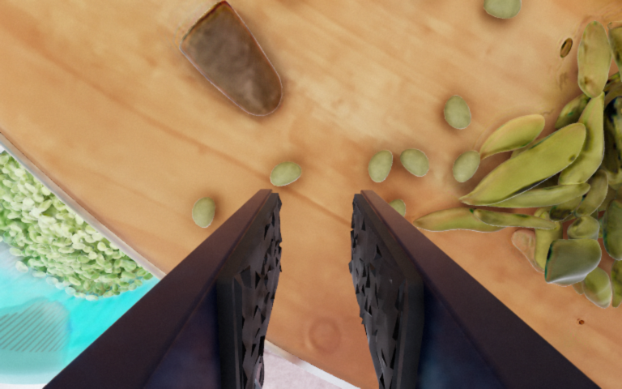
In the real scene, the pod at (x=585, y=161) and the shelled bean at (x=201, y=218) are separated by 15.1 cm, point to point.
From the spot at (x=130, y=348) to the spot at (x=374, y=331) it is 4.1 cm.
The real-world distance between the spot at (x=364, y=99) and the spot at (x=254, y=333) is approximately 10.2 cm.
Straight-line distance, the spot at (x=358, y=126) to the spot at (x=29, y=53): 13.8 cm.
The distance from the camera to the pod at (x=585, y=161) comes out to 10.9 cm.
Of the two, the shelled bean at (x=201, y=218) and the spot at (x=130, y=348), the one nearest the camera is the spot at (x=130, y=348).
